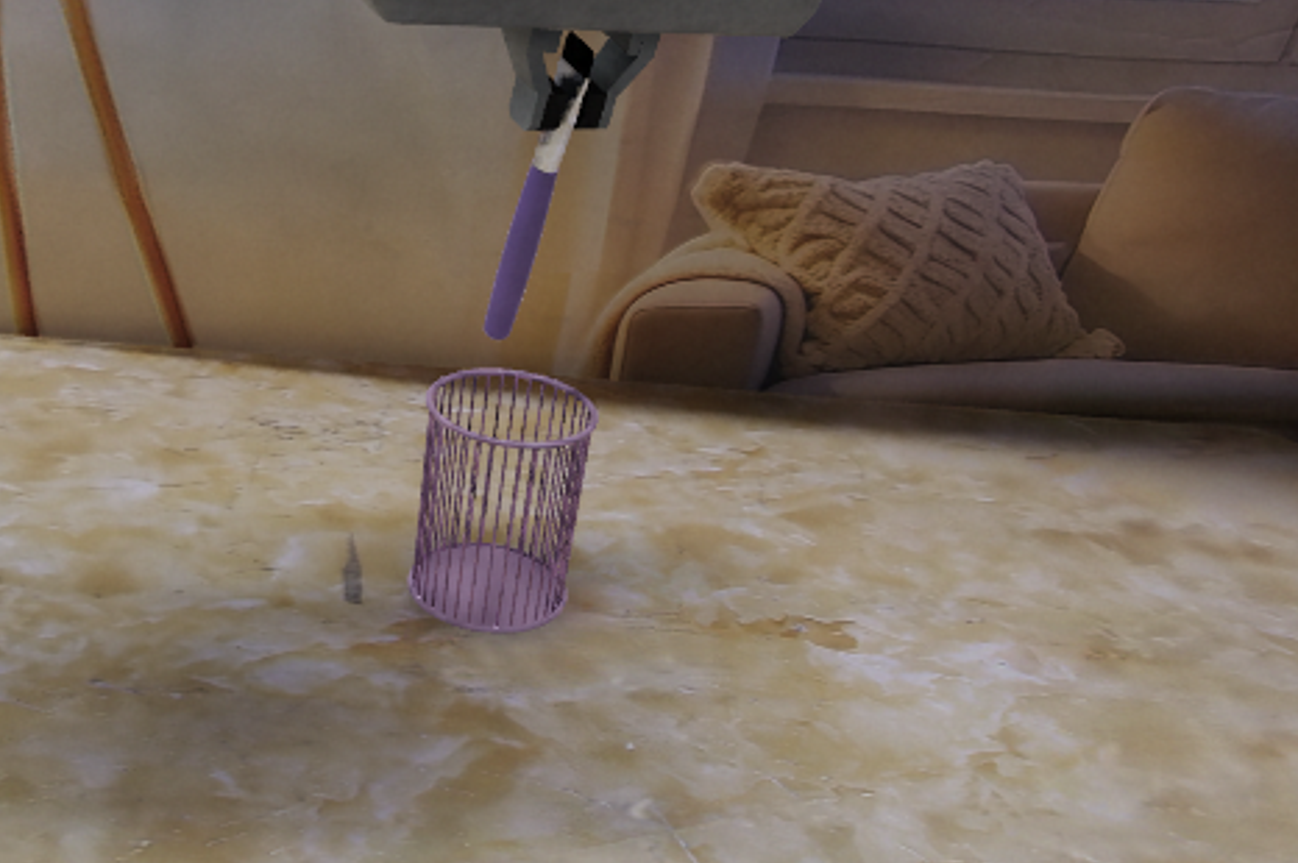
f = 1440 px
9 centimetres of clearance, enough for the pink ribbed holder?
yes
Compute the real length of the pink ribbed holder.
12 centimetres
